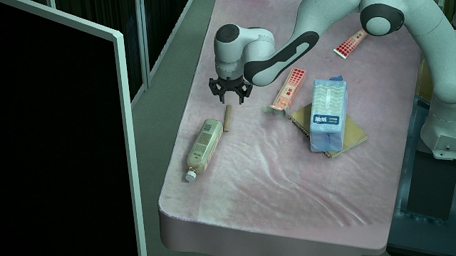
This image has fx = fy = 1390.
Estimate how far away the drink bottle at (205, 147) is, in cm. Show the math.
Real span ≈ 6.6 cm
Edge pixels: (194, 142), (213, 151)
Span in pixels = √((213 - 194)² + (151 - 142)²) = 21 px
Distance = focal length · real span / span in pixels = 1390 · 6.6 / 21 = 436.9 cm
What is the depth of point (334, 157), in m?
4.309
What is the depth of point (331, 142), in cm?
427.8
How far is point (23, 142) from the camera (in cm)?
383.9
